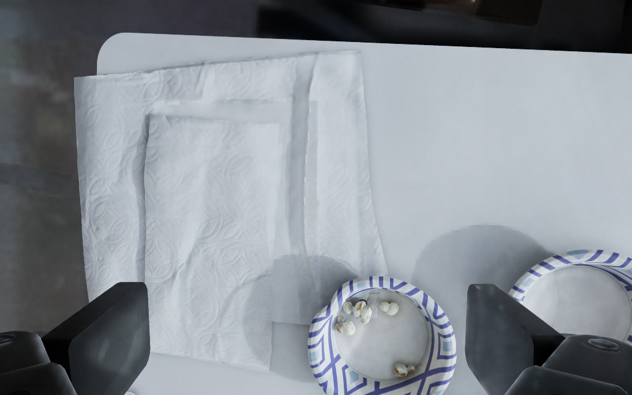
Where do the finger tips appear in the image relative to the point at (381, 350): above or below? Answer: The finger tips appear above the point at (381, 350) in the image.
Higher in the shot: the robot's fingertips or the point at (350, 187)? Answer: In the shot, the point at (350, 187) appears higher than the robot's fingertips.
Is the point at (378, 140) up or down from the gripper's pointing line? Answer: It's up in the gripper's frame.
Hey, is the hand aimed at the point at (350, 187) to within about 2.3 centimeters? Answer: No.
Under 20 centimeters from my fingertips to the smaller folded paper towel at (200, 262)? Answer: No.
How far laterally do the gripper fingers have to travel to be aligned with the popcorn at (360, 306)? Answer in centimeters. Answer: My estimate is 5.0 centimeters to the right.
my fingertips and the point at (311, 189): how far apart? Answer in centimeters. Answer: I estimate 35.7 centimeters.
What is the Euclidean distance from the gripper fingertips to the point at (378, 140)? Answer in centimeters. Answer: That's about 36.4 centimeters.
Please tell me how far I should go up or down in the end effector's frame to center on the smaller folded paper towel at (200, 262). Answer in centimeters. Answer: It's 8.6 centimeters down in the gripper's frame.
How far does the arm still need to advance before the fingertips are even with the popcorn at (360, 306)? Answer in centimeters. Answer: Approx. 33.9 centimeters.
